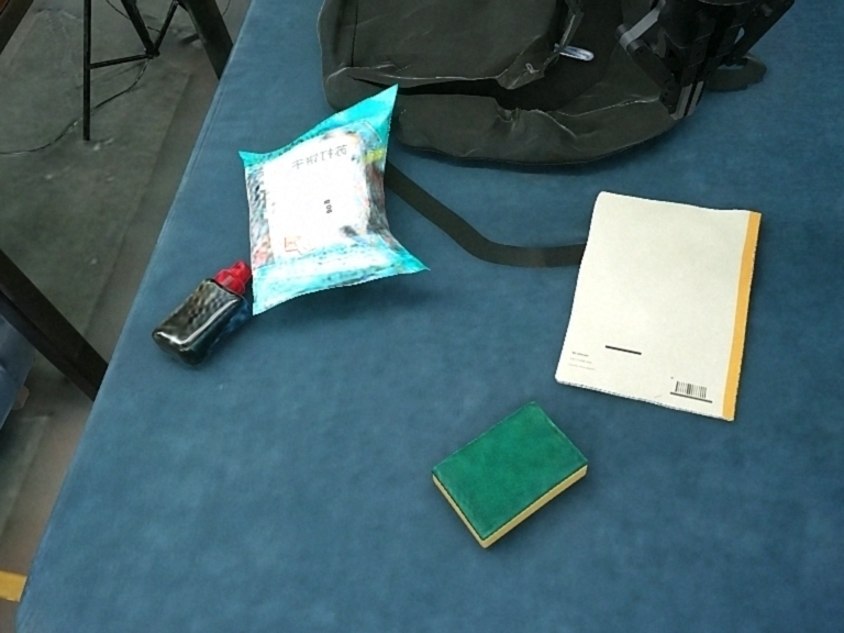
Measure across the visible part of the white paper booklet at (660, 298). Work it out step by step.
Actual span ~ 14.4 cm
Opposite edges: (577, 281), (747, 317)
Span in pixels = sqrt((747 - 577)**2 + (317 - 281)**2) = 174 px
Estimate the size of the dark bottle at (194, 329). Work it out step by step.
Actual span ~ 7.9 cm
Opposite edges: (170, 354), (233, 291)
Span in pixels = sqrt((233 - 170)**2 + (354 - 291)**2) = 89 px
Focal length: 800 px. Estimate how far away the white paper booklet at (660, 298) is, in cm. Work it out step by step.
Distance = focal length * actual span / span in pixels = 800 * 14.4 / 174 = 66.2 cm
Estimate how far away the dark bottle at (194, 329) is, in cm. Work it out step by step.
Distance = focal length * actual span / span in pixels = 800 * 7.9 / 89 = 71.0 cm
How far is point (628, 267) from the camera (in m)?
0.709
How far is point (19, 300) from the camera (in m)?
1.308
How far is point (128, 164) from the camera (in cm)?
200.7
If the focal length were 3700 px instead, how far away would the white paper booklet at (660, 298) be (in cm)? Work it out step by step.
Distance = focal length * actual span / span in pixels = 3700 * 14.4 / 174 = 306.2 cm
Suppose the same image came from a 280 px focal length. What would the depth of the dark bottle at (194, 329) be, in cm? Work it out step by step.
Distance = focal length * actual span / span in pixels = 280 * 7.9 / 89 = 24.9 cm
